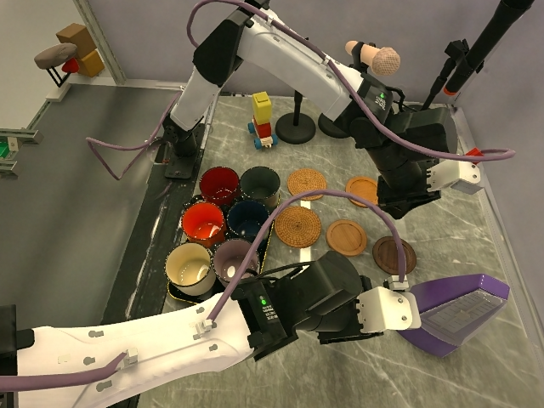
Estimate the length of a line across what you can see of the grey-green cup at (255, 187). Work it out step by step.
Physical size ~ 9.2 cm
Edge pixels: (239, 185), (279, 192)
Size in pixels = sqrt((279 - 239)**2 + (192 - 185)**2) = 41 px
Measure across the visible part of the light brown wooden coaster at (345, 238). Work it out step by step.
Physical size ~ 9.0 cm
Edge pixels: (328, 228), (365, 247)
Size in pixels = sqrt((365 - 328)**2 + (247 - 228)**2) = 42 px
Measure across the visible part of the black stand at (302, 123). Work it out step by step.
Physical size ~ 10.5 cm
Edge pixels: (286, 114), (316, 131)
Size in pixels = sqrt((316 - 286)**2 + (131 - 114)**2) = 34 px
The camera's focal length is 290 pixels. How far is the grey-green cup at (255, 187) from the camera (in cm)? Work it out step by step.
Distance = focal length * physical size / size in pixels = 290 * 9.2 / 41 = 65.1 cm
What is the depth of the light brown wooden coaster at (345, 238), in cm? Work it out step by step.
Distance = focal length * physical size / size in pixels = 290 * 9.0 / 42 = 62.1 cm
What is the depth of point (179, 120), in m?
0.641
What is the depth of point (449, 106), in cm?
89.0
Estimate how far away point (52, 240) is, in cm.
68.2
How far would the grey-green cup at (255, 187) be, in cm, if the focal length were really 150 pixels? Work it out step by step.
Distance = focal length * physical size / size in pixels = 150 * 9.2 / 41 = 33.7 cm
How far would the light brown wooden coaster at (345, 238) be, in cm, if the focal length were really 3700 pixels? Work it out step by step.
Distance = focal length * physical size / size in pixels = 3700 * 9.0 / 42 = 792.9 cm
